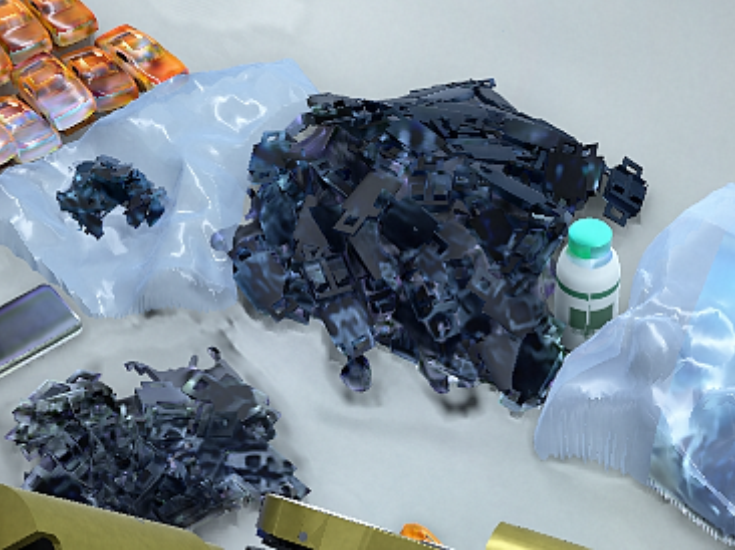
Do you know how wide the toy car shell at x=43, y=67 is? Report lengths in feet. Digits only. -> 0.2
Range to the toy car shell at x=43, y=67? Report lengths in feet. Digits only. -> 6.2
